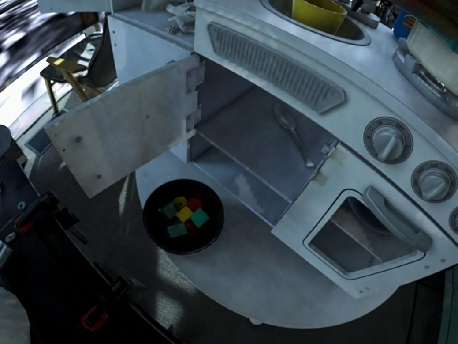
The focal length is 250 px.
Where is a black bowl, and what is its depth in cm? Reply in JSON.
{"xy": [213, 206], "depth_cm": 55.5}
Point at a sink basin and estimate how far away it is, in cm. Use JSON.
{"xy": [347, 27], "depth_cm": 30.5}
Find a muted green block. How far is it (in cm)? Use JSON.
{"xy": [179, 236], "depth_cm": 50.4}
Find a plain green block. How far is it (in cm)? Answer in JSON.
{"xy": [201, 217], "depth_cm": 53.7}
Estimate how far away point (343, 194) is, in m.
0.308
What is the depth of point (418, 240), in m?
0.225
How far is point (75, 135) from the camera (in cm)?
29.3
